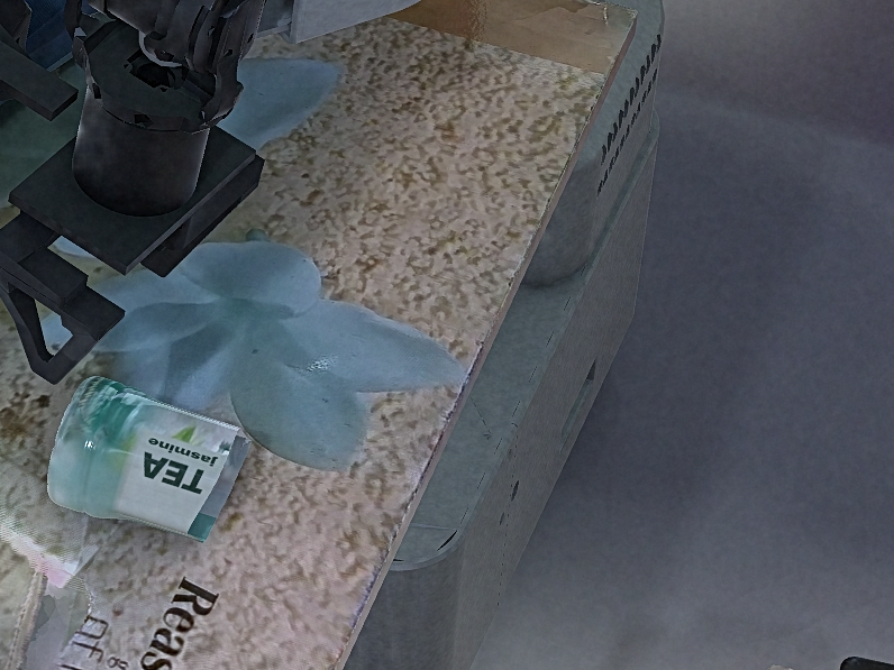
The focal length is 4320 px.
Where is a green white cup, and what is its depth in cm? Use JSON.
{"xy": [137, 440], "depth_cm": 204.2}
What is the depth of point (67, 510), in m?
2.091
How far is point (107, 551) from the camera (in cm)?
207.3
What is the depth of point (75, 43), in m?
1.891
